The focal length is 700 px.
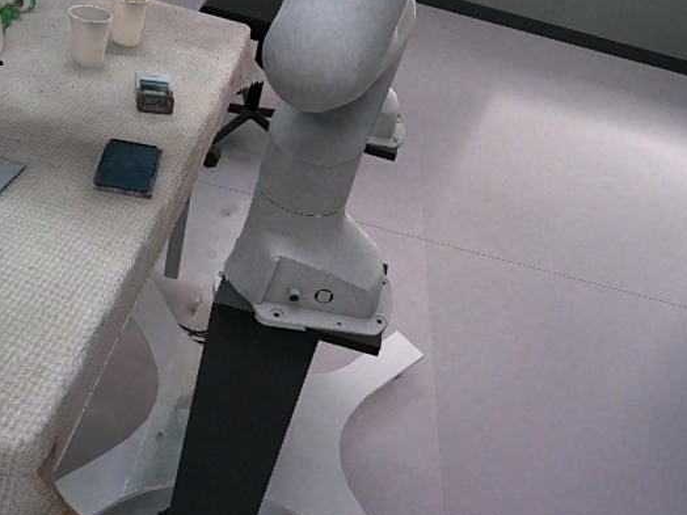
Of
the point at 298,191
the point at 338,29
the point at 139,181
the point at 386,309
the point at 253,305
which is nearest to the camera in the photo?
the point at 338,29

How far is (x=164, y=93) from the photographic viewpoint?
46.82 inches

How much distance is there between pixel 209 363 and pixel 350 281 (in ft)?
0.767

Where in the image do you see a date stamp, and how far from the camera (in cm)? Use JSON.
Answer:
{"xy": [147, 88], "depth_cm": 119.7}

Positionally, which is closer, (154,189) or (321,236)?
(321,236)

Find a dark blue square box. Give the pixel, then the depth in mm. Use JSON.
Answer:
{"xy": [117, 165], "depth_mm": 1005}

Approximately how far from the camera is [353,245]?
84.7 cm

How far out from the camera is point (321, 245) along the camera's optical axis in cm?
81.8

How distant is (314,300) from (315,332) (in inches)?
1.50

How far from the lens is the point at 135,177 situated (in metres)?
0.995

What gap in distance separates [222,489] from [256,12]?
5.512ft

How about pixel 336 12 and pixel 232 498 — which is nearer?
pixel 336 12

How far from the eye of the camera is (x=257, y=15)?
7.467 feet

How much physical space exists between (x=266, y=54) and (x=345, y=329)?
0.360m

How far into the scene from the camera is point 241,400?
959 millimetres

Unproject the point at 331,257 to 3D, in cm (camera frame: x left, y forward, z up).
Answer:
(1.5, 82.6, 0.0)

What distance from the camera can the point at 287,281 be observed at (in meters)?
0.832

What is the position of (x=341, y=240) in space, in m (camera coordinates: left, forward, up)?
(0.003, 0.834, 0.020)

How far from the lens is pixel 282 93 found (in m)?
0.647
